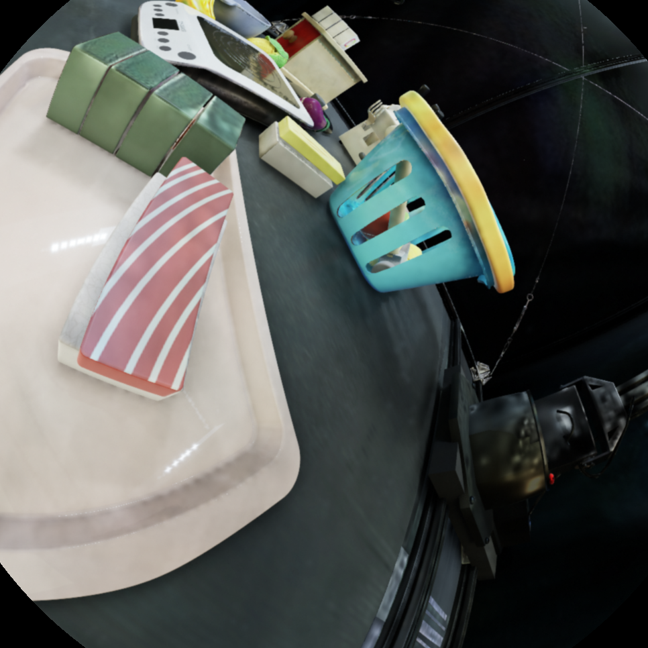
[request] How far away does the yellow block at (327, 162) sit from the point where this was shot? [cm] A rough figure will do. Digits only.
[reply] 21
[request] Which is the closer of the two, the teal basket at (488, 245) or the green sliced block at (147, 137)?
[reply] green sliced block
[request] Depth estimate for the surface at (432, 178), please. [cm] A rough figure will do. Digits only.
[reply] 18
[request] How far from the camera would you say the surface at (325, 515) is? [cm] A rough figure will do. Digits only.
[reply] 12
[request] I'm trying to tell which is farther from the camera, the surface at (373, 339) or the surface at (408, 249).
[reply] surface at (408, 249)
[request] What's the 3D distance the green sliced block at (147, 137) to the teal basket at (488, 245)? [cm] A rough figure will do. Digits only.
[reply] 20
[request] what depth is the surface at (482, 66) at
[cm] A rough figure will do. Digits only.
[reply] 39
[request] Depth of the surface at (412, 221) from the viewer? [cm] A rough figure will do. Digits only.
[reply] 21
